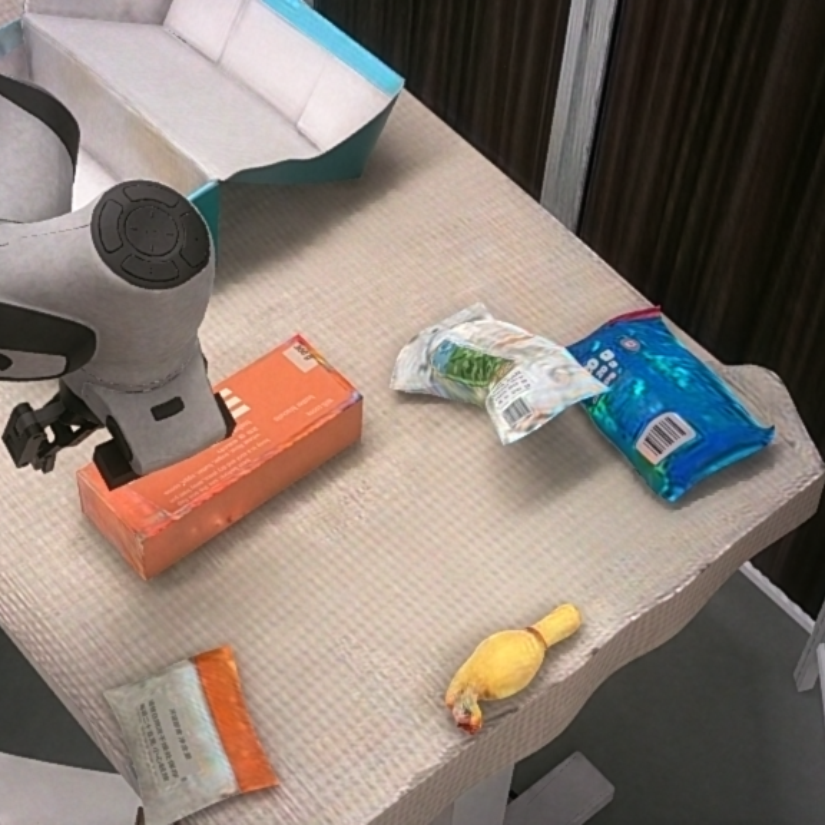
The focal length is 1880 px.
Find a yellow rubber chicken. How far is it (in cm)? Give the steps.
Pixel: (494, 679)
Edge pixels: (488, 638), (529, 680)
Size in pixels = √((529 - 488)² + (680 - 638)²) = 59 px
Physical size ≈ 4.3 cm
Depth = focal length × physical size / size in pixels = 1880 × 4.3 / 59 = 137.0 cm
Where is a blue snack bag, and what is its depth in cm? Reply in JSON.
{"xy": [648, 377], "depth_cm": 155.1}
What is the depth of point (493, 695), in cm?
138.4
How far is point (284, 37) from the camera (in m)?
1.757
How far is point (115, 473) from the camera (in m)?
1.202
